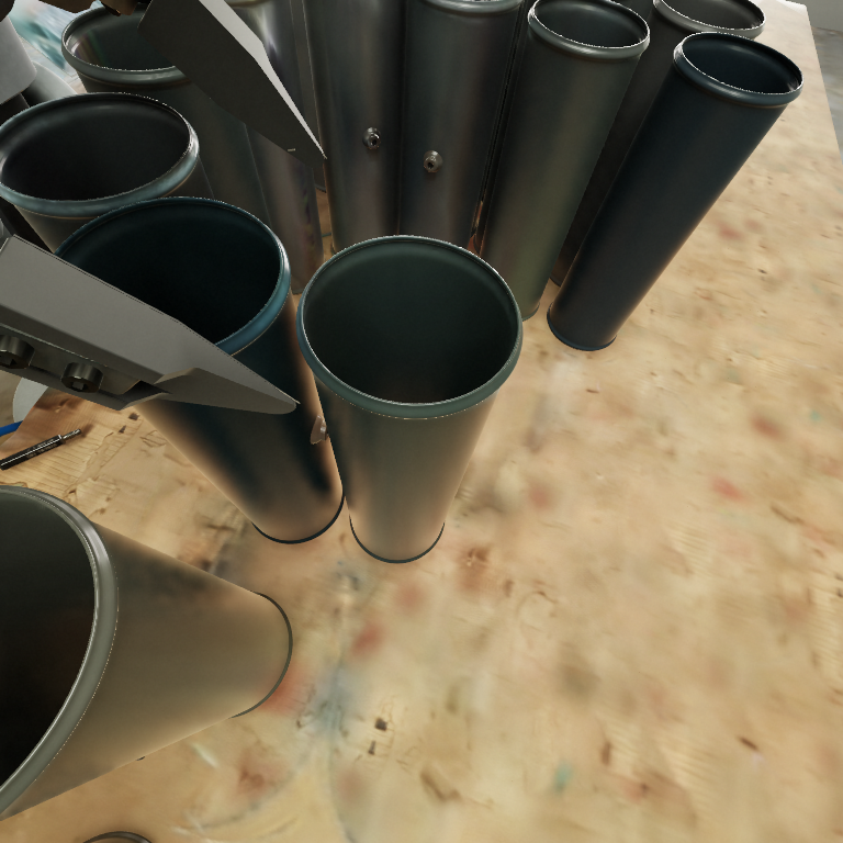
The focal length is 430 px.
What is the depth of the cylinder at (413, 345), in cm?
22.8
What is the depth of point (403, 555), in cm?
36.3
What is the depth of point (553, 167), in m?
0.36
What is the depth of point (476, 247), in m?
0.57
